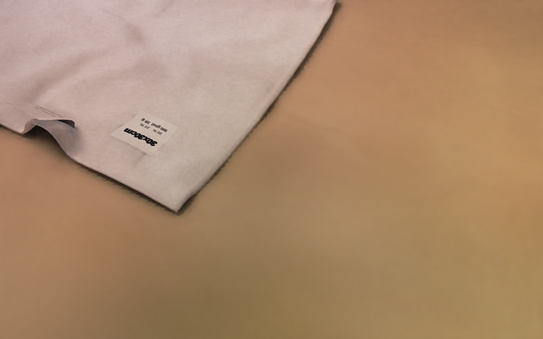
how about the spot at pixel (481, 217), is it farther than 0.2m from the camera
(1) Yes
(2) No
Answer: (1) Yes
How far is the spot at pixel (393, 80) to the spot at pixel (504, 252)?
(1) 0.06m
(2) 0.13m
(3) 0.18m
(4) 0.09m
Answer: (3) 0.18m
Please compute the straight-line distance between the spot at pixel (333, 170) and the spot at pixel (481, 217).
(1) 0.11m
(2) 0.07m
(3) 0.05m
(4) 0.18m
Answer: (1) 0.11m
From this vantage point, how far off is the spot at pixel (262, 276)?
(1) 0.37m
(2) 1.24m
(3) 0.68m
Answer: (1) 0.37m
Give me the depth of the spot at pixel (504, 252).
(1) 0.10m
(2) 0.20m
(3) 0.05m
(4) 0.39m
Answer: (4) 0.39m
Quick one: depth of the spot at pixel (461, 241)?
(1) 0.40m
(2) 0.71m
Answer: (1) 0.40m
